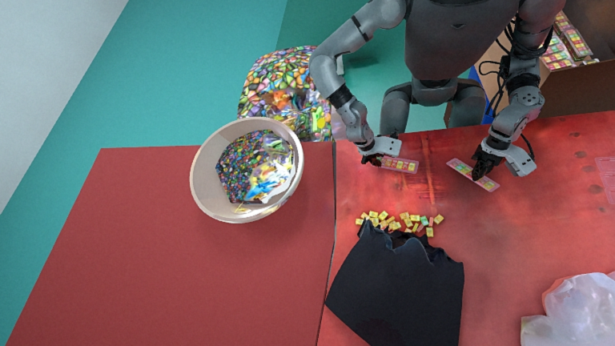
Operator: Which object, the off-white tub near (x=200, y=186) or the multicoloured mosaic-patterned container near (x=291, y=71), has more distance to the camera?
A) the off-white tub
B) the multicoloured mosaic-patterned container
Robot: B
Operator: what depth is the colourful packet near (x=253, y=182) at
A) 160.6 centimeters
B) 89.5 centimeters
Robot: B
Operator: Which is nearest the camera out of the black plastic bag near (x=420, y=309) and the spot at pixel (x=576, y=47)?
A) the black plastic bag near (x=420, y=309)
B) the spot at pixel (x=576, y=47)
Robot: A
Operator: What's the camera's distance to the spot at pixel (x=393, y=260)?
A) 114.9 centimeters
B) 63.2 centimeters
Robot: B
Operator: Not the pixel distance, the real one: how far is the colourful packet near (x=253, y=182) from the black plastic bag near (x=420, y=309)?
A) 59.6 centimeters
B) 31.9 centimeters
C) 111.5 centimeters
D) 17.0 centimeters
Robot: A
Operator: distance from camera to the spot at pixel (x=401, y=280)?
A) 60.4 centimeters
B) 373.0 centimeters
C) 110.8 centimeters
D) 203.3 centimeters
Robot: A
